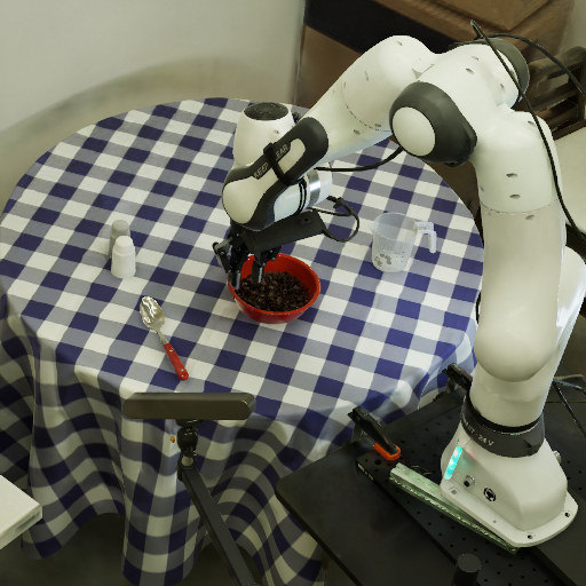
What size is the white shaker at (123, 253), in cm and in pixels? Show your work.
True span ≈ 7.8 cm
Endpoints: (123, 235), (123, 278)
Span in pixels = 278 − 235 = 43 px
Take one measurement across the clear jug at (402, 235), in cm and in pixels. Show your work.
True span ≈ 9.7 cm
Endpoints: (399, 212), (406, 264)
Span in pixels = √((406 − 399)² + (264 − 212)²) = 52 px
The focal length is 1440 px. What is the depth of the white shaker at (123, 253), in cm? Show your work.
Depth = focal length × true span ÷ span in pixels = 1440 × 7.8 ÷ 43 = 261.2 cm
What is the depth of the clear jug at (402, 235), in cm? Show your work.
Depth = focal length × true span ÷ span in pixels = 1440 × 9.7 ÷ 52 = 268.6 cm
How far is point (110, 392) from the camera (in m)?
2.392
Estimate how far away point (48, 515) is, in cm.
262.1
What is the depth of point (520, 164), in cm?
184.2
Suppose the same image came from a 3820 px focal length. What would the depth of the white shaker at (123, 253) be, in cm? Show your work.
Depth = focal length × true span ÷ span in pixels = 3820 × 7.8 ÷ 43 = 692.9 cm
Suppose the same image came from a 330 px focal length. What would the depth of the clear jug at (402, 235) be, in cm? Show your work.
Depth = focal length × true span ÷ span in pixels = 330 × 9.7 ÷ 52 = 61.6 cm
